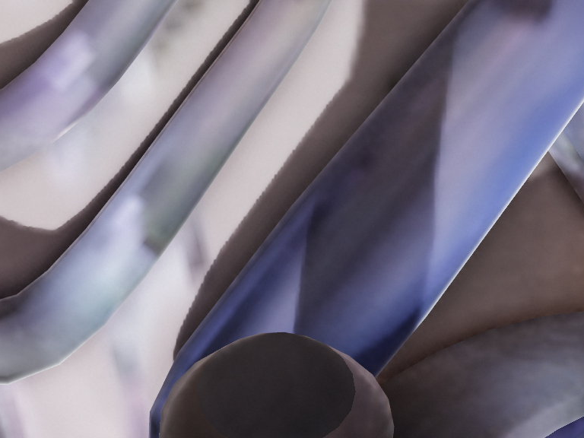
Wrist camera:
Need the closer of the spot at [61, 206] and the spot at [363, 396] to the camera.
The spot at [363, 396]

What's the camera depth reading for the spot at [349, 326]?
Around 163 millimetres

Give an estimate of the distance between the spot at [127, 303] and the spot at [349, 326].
Around 51 millimetres

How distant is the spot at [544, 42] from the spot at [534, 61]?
Around 4 millimetres

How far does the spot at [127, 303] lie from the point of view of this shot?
Around 185 millimetres

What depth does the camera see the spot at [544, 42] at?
Around 169 millimetres

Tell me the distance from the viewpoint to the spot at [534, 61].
Around 168 millimetres

